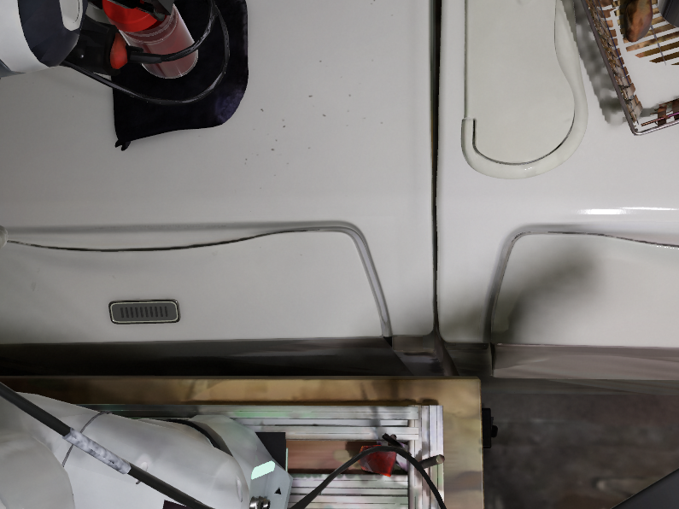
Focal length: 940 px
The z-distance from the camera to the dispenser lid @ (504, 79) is 104.6 cm.
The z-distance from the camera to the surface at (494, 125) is 103.7 cm.
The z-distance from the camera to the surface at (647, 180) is 100.5 cm.
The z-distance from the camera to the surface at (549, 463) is 184.1 cm.
